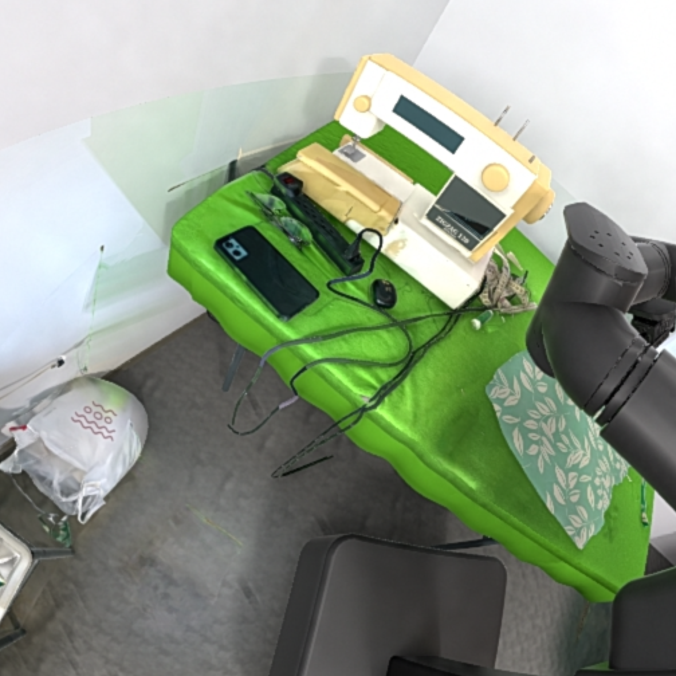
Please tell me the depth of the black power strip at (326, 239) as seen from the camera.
67.2cm

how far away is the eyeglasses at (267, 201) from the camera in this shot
67.8cm

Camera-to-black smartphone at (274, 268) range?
61.2cm

